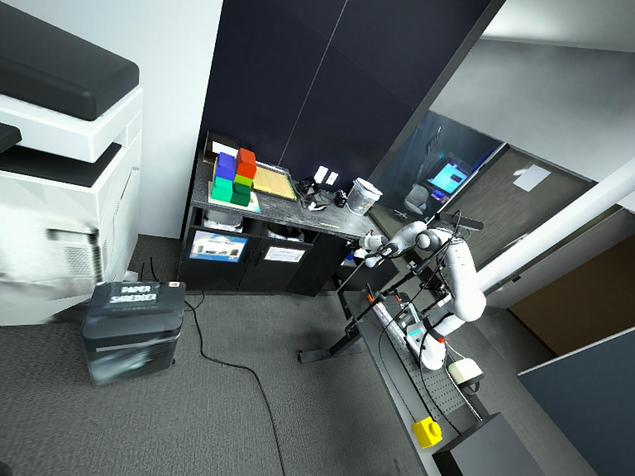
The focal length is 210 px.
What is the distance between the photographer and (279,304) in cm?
188.0

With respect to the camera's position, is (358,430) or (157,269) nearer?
(358,430)

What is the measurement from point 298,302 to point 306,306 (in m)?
0.09

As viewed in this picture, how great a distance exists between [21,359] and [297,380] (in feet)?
4.59

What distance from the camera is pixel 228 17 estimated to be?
1.08 m

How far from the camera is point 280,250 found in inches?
58.88

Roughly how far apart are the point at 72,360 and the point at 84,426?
0.32 m

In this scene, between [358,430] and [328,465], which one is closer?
[328,465]

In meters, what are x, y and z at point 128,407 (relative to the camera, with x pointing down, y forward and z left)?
(0.825, 1.033, 0.918)

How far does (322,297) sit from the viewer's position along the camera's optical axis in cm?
219.6

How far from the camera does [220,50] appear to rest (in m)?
1.16

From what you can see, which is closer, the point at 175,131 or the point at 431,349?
the point at 431,349

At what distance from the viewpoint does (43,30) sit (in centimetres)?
76.2

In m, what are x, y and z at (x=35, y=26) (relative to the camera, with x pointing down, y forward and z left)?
(-0.744, 0.750, 0.995)

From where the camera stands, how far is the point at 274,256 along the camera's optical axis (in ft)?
4.97

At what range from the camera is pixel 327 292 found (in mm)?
2285

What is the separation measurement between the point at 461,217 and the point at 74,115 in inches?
50.60

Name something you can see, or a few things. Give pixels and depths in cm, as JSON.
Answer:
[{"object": "blue toy brick", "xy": [225, 170], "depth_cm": 113.2}, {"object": "paper cutter", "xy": [280, 184], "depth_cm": 152.5}, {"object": "paper shredder", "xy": [152, 315], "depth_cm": 91.4}, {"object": "open black cabinet door", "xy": [316, 278], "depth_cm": 183.3}, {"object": "clear plastic tub", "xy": [363, 192], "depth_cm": 179.6}]
